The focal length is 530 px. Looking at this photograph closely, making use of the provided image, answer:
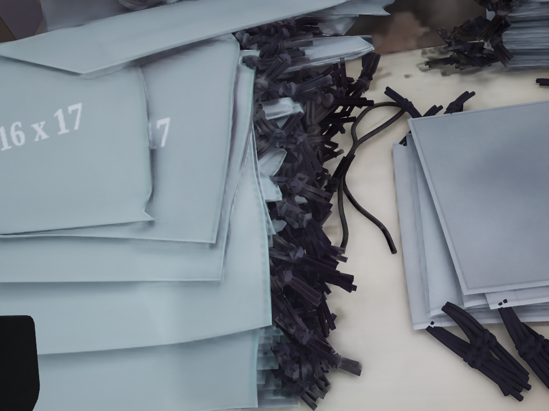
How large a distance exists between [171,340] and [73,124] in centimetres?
15.2

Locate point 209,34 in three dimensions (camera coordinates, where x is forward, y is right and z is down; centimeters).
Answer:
(34.9, -4.3, -11.3)

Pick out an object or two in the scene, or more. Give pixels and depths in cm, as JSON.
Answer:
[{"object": "black cord", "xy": [342, 217], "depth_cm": 40.3}]

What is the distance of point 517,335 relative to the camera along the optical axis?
31.9 cm

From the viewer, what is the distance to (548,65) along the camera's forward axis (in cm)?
45.3

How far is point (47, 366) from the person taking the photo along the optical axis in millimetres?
309

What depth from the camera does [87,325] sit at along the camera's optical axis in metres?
0.29

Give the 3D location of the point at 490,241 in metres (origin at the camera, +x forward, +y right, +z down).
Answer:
(0.345, 0.142, 0.024)

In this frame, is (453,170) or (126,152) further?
(453,170)

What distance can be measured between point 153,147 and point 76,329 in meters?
0.11

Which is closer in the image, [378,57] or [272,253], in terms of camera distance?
[272,253]

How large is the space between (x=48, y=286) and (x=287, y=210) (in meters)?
0.15

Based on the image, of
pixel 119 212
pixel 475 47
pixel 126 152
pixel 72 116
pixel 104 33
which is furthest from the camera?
pixel 475 47

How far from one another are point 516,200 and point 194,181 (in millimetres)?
220

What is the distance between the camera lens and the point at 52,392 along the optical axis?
305 mm

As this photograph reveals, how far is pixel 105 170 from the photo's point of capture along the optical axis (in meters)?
0.31

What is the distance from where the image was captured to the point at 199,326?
284mm

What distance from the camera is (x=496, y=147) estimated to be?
1.293 ft
